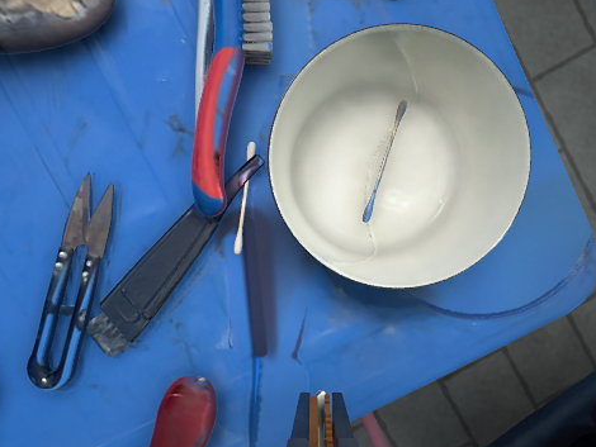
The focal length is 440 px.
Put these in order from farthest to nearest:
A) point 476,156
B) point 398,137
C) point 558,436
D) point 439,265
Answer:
point 558,436
point 398,137
point 476,156
point 439,265

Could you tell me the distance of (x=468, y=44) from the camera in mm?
182

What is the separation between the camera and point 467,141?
0.225m

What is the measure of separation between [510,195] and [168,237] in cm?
17.5

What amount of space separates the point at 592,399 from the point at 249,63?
0.428m

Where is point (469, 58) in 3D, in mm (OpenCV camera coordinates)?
(74, -71, 188)

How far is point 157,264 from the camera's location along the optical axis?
0.798ft

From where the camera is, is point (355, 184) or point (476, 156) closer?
point (476, 156)

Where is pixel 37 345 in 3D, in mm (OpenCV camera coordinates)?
(-145, 68, 247)

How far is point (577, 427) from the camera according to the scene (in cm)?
40.3

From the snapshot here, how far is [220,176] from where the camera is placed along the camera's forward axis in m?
0.228

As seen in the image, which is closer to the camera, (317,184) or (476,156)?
(476,156)

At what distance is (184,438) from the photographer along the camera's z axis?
23.2cm

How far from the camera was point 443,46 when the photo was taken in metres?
0.189

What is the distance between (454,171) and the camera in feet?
0.782

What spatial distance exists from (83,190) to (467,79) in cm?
20.9

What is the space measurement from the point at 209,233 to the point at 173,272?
3.0 centimetres
